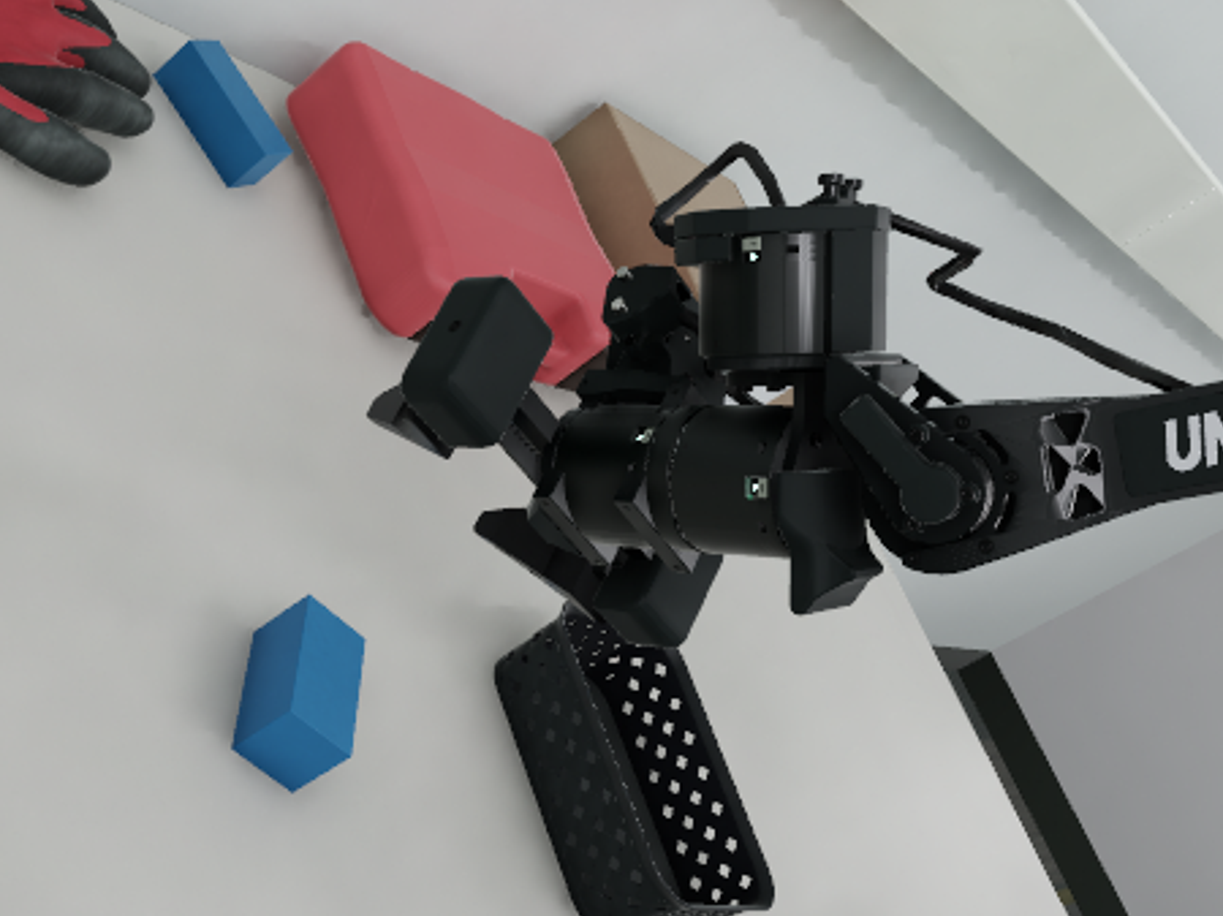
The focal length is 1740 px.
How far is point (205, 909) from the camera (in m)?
0.743
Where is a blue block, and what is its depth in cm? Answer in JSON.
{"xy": [292, 656], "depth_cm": 82.1}
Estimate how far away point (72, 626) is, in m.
0.766
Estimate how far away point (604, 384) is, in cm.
69.0
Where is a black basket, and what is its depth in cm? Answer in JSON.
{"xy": [604, 857], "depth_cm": 96.2}
